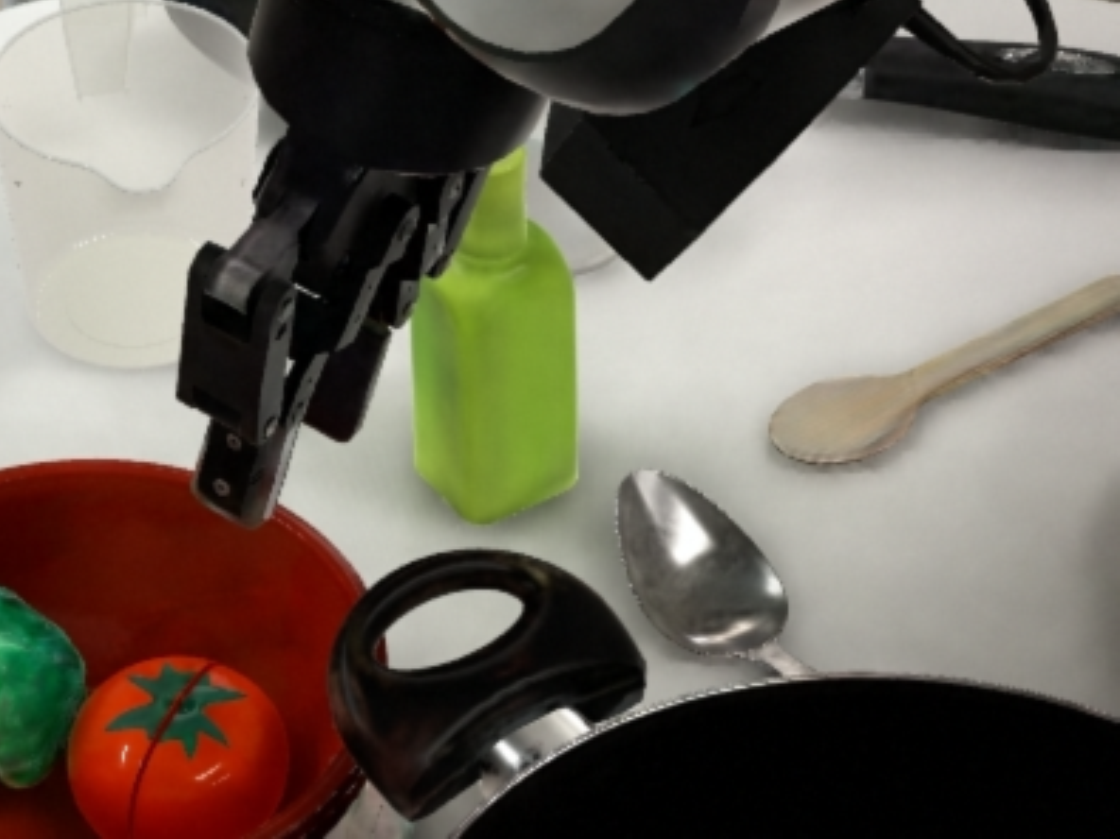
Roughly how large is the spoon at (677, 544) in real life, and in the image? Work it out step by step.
Physical span ≈ 6.8 cm
Opposite edges: (630, 473), (758, 666)
Span in pixels = sqrt((758 - 630)^2 + (666 - 473)^2) = 232 px
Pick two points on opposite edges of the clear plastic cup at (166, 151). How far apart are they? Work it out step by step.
Physical span ≈ 7.7 cm
Opposite edges: (2, 183), (257, 135)
Span in pixels = sqrt((257 - 2)^2 + (183 - 135)^2) = 259 px
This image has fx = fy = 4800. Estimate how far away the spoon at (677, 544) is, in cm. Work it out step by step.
Depth = focal length * physical span / span in pixels = 4800 * 6.8 / 232 = 140.7 cm
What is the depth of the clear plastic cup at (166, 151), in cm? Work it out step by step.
Depth = focal length * physical span / span in pixels = 4800 * 7.7 / 259 = 142.7 cm
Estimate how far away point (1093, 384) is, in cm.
142.2
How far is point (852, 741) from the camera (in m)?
1.199
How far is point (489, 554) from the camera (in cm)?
121.9
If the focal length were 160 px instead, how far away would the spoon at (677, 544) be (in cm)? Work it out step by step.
Depth = focal length * physical span / span in pixels = 160 * 6.8 / 232 = 4.7 cm
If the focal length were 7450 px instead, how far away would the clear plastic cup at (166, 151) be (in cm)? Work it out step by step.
Depth = focal length * physical span / span in pixels = 7450 * 7.7 / 259 = 221.5 cm
